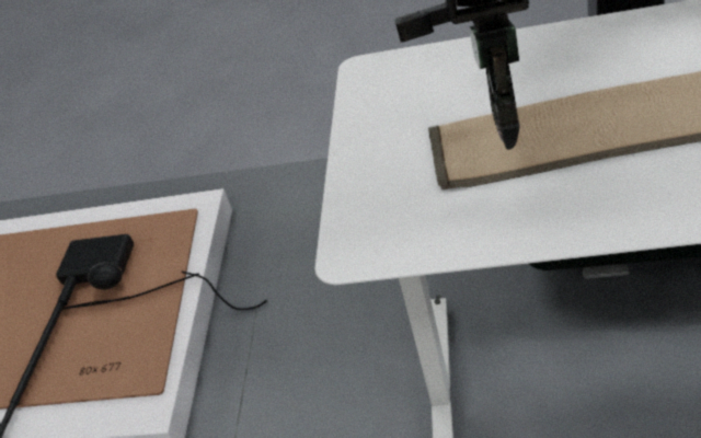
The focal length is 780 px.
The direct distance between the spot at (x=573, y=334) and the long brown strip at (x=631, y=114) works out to 82 cm.
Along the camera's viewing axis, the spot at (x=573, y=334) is 188 cm out.
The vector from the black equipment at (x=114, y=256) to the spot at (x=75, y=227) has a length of 31 cm.
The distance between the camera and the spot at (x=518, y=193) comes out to 112 cm.
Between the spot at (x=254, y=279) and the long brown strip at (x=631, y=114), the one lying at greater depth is the spot at (x=254, y=279).
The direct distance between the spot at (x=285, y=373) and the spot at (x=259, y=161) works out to 92 cm.
